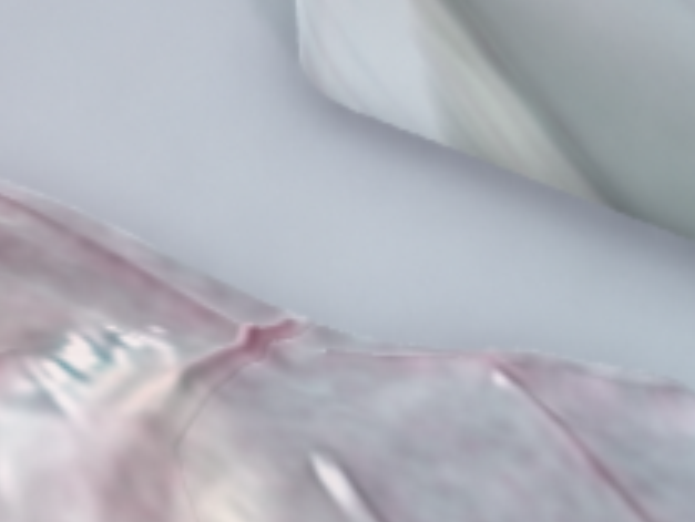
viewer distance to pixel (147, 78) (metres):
0.580
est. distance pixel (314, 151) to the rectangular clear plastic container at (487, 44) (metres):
0.041
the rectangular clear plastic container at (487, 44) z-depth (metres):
0.543
